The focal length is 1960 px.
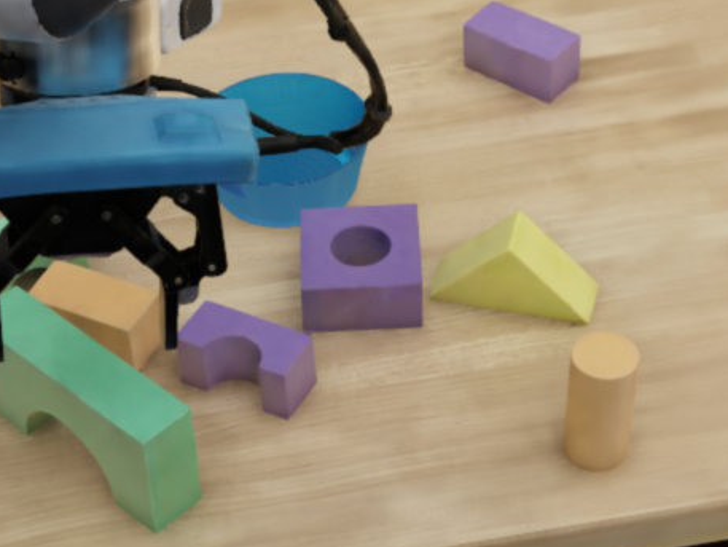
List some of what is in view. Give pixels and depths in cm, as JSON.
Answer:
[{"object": "purple arch", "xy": [274, 367], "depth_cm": 114.8}, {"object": "bigger green arch", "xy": [104, 402], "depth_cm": 107.9}, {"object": "yellow triangle", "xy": [547, 287], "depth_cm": 120.8}, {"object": "orange cylinder", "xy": [607, 372], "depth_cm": 108.3}]

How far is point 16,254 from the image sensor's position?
99.5cm

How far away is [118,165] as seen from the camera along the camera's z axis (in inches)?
35.20

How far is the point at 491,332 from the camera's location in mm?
1219

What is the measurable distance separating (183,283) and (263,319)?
0.155m

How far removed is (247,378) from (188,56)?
34.2 centimetres

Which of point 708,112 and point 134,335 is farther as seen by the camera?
point 708,112

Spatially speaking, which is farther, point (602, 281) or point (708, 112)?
point (708, 112)

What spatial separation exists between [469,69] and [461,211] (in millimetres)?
157

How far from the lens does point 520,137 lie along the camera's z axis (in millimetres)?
1359

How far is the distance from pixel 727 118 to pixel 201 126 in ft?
1.874

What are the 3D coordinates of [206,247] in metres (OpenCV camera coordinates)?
(-0.083, -0.013, 1.022)

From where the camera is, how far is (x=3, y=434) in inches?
46.01

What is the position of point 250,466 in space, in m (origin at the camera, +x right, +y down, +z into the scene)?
(-0.066, 0.113, 1.144)

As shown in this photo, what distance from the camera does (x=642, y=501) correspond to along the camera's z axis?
1114mm

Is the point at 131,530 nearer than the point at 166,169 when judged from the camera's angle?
No

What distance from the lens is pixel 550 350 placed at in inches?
47.48

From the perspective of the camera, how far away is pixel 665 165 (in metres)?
1.332
